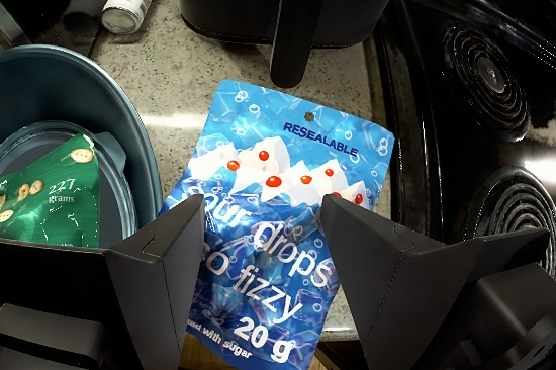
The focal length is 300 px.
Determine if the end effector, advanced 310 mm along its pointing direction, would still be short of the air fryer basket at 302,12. no
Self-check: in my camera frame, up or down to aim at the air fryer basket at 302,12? up
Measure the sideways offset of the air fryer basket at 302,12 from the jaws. 46 mm to the right
